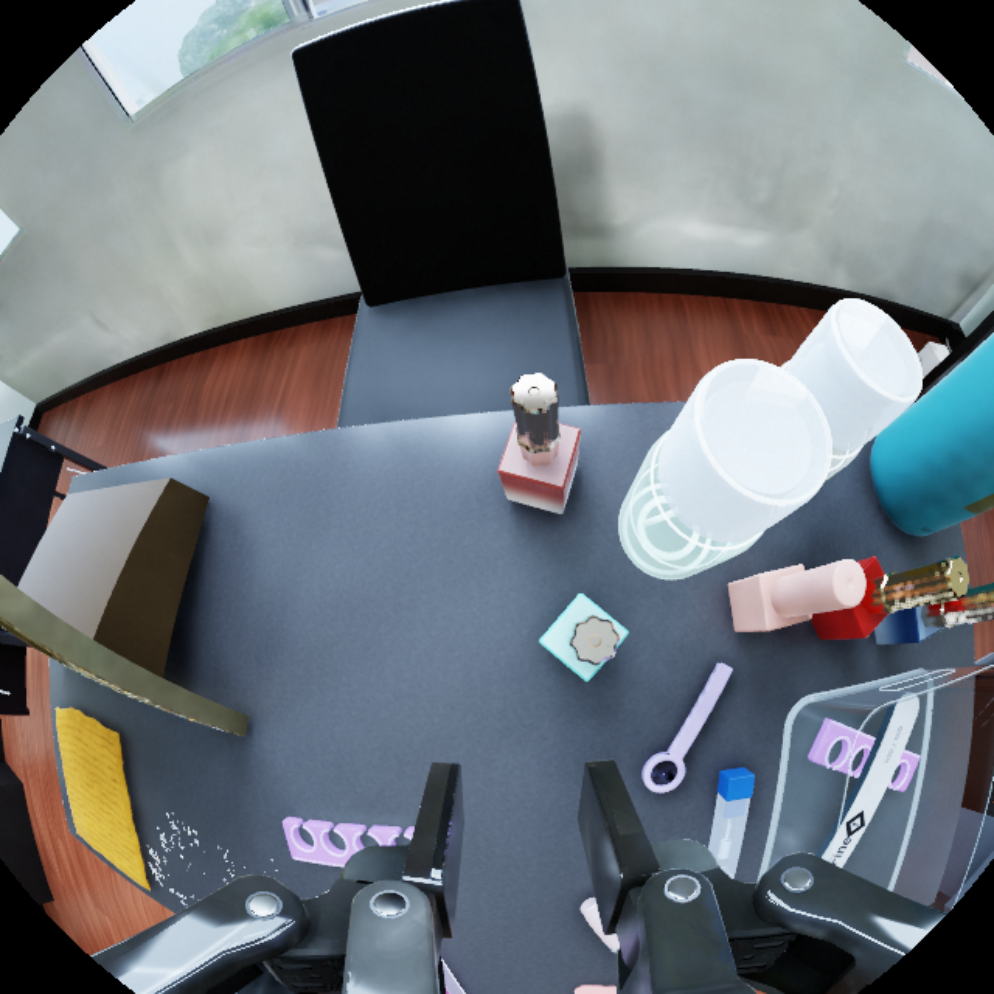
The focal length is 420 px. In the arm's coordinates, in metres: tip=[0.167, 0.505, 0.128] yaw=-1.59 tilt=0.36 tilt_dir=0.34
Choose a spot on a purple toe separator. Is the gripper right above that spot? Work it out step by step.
Purple toe separator: pixel (330, 856)
Where the gripper would land: (538, 711)
Error right in the image ≈ -0.114 m
Error up in the image ≈ -0.098 m
Image right, in the arm's axes = (cos(yaw), sin(yaw)) = (cos(-1.59), sin(-1.59)) = (-0.019, -1.000)
Image up, in the arm's axes = (-sin(yaw), cos(yaw)) = (1.000, -0.019)
Move = error right × image right + error up × image up = -0.114 × (-0.019, -1.000) + (-0.098) × (1.000, -0.019) = (-0.096, 0.116) m
New position = tip + move = (0.167, 0.505) + (-0.096, 0.116) = (0.071, 0.621) m
Length of the move = √((-0.096)² + 0.116²) = 0.151 m
Lined up (within 0.02 m)? 0.151 ≥ 0.02, so no
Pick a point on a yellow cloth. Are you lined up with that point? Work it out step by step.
Yellow cloth: pixel (83, 740)
Where the gripper would land: (538, 711)
Error right in the image ≈ -0.389 m
Error up in the image ≈ -0.100 m
Image right, in the arm's axes = (cos(yaw), sin(yaw)) = (cos(-1.59), sin(-1.59)) = (-0.019, -1.000)
Image up, in the arm's axes = (-sin(yaw), cos(yaw)) = (1.000, -0.019)
Move = error right × image right + error up × image up = -0.389 × (-0.019, -1.000) + (-0.100) × (1.000, -0.019) = (-0.093, 0.391) m
New position = tip + move = (0.167, 0.505) + (-0.093, 0.391) = (0.074, 0.896) m
Length of the move = √((-0.093)² + 0.391²) = 0.402 m
Lined up (within 0.02 m)? 0.402 ≥ 0.02, so no
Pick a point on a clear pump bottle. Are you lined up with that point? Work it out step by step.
Clear pump bottle: pixel (749, 479)
Where the gripper would land: (538, 711)
Error right in the image ≈ 0.058 m
Error up in the image ≈ 0.074 m
Image right, in the arm's axes = (cos(yaw), sin(yaw)) = (cos(-1.59), sin(-1.59)) = (-0.019, -1.000)
Image up, in the arm's axes = (-sin(yaw), cos(yaw)) = (1.000, -0.019)
Move = error right × image right + error up × image up = 0.058 × (-0.019, -1.000) + 0.074 × (1.000, -0.019) = (0.073, -0.059) m
New position = tip + move = (0.167, 0.505) + (0.073, -0.059) = (0.240, 0.446) m
Length of the move = √(0.073² + (-0.059)²) = 0.094 m
Lined up (within 0.02 m)? 0.094 ≥ 0.02, so no
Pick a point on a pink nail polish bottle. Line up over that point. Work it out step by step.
Pink nail polish bottle: pixel (754, 590)
Where the gripper would land: (538, 711)
Error right in the image ≈ 0.098 m
Error up in the image ≈ 0.051 m
Image right, in the arm's axes = (cos(yaw), sin(yaw)) = (cos(-1.59), sin(-1.59)) = (-0.019, -1.000)
Image up, in the arm's axes = (-sin(yaw), cos(yaw)) = (1.000, -0.019)
Move = error right × image right + error up × image up = 0.098 × (-0.019, -1.000) + 0.051 × (1.000, -0.019) = (0.049, -0.099) m
New position = tip + move = (0.167, 0.505) + (0.049, -0.099) = (0.216, 0.406) m
Length of the move = √(0.049² + (-0.099)²) = 0.110 m
Lined up before the move (within 0.02 m)? 0.110 ≥ 0.02, so no
